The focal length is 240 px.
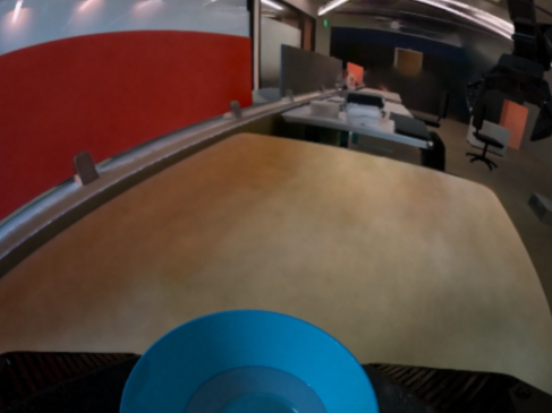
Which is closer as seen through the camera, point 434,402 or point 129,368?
point 434,402

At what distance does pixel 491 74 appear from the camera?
22.6 cm

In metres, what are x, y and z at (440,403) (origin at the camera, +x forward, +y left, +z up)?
(0.032, -0.037, -0.044)

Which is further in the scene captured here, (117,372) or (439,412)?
(117,372)

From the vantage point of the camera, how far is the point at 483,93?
0.793ft

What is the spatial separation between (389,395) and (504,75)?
435 mm

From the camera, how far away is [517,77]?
191 mm

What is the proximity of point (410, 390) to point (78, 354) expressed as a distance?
0.10 meters

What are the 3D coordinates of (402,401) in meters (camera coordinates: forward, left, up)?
(0.040, -0.031, -0.048)

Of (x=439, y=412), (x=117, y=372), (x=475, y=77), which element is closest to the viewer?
(x=439, y=412)

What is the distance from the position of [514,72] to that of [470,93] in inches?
3.69

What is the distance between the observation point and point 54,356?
4.0cm

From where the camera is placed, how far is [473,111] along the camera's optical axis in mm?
241

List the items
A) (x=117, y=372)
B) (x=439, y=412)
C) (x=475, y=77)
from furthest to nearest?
(x=475, y=77) → (x=117, y=372) → (x=439, y=412)

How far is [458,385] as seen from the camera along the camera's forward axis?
0.04m

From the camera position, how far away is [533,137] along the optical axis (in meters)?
0.17

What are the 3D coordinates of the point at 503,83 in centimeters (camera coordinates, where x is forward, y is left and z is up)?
(21.9, -35.4, 19.0)

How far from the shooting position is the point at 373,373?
59 mm

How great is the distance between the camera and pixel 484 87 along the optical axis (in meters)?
0.24

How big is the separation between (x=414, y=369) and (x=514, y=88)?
1.418 ft

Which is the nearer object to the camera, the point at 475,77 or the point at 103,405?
the point at 103,405

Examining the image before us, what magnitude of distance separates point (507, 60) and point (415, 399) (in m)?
0.45

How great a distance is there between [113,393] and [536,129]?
0.42m
